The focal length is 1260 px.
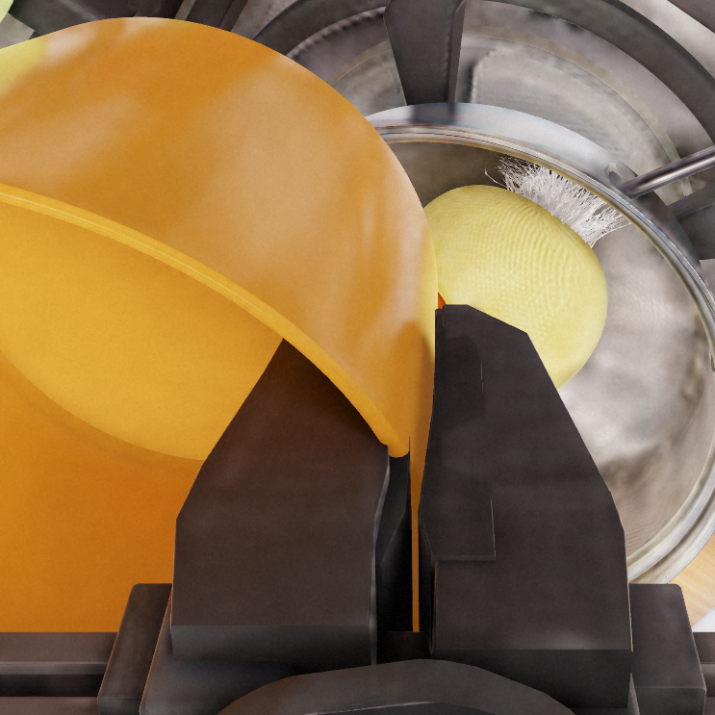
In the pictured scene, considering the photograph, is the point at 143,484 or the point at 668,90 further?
the point at 668,90

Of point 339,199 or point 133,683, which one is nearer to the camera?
point 133,683

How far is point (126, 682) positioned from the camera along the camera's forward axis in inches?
3.52

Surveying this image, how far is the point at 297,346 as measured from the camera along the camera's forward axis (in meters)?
0.092

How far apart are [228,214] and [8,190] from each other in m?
0.018

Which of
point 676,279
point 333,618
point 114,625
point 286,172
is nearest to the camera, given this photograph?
point 333,618

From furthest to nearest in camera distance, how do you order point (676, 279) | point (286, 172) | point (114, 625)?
1. point (676, 279)
2. point (114, 625)
3. point (286, 172)

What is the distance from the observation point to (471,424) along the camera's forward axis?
0.104 metres

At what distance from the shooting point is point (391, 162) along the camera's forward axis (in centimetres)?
13.8

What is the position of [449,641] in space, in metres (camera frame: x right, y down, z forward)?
(0.006, 0.018, 0.082)

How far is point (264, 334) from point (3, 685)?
0.067 m

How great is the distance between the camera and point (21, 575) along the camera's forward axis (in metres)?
0.155

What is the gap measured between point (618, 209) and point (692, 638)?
10.4 cm

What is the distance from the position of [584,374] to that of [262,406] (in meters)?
0.135

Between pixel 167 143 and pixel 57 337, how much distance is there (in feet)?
0.223

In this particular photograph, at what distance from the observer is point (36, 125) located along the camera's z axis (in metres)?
0.095

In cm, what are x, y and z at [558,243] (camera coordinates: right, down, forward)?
(3.1, -1.8, 19.3)

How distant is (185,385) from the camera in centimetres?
16.4

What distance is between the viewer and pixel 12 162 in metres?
0.088

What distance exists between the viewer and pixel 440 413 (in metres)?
0.105

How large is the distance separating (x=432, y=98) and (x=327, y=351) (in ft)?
0.414

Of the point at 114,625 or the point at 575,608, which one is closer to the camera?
the point at 575,608

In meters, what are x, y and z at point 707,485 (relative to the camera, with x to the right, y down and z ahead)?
(0.057, 0.021, 0.204)
